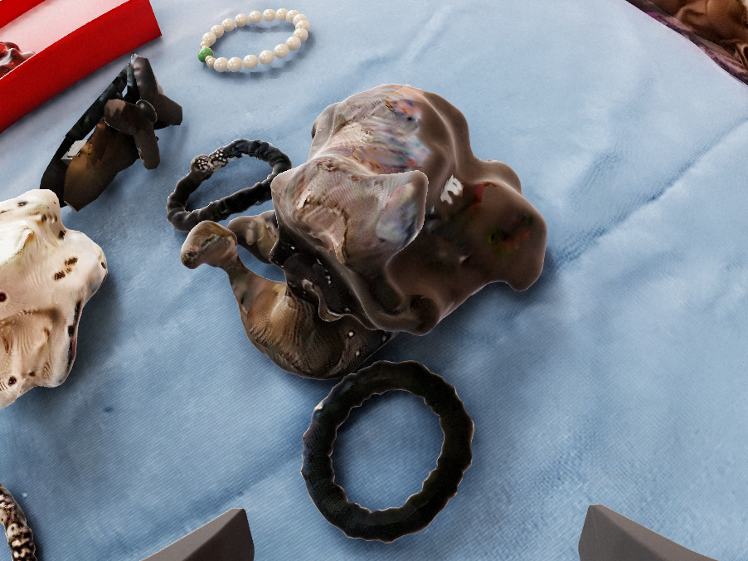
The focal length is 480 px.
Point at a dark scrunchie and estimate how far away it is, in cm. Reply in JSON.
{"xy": [432, 245], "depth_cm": 14.3}
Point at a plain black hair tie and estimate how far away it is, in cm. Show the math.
Position in the image: (316, 462)
Edges: (325, 519), (446, 381)
Span in pixels = sqrt((446 - 325)^2 + (519 - 381)^2) = 184 px
True span ≈ 5.9 cm
Distance from the camera = focal length * true span / span in pixels = 480 * 5.9 / 184 = 15.4 cm
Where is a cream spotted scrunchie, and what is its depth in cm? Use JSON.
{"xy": [5, 324], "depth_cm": 14.0}
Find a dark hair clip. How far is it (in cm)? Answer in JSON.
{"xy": [121, 129], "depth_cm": 18.6}
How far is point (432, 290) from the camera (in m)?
0.143
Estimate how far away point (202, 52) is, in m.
0.239
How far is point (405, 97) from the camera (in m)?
0.130
